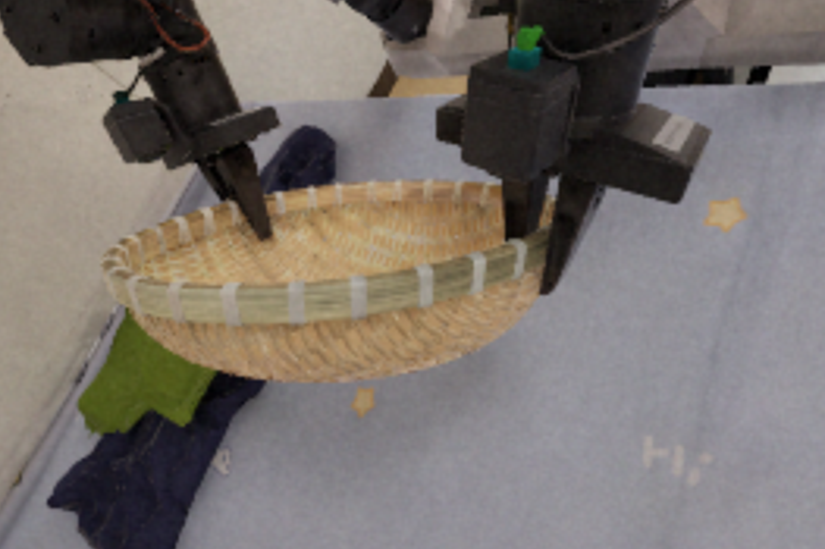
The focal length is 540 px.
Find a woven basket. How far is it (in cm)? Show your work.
Position in the image: (299, 343)
Endpoints: (125, 305), (545, 261)
Size in the image = sqrt((545 - 125)^2 + (305 - 261)^2) = 422 px
True size: about 19.7 cm
Depth = focal length * true size / size in the image = 540 * 19.7 / 422 = 25.2 cm
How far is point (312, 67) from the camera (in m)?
1.40
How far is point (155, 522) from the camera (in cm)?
72.0
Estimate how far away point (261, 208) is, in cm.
42.8
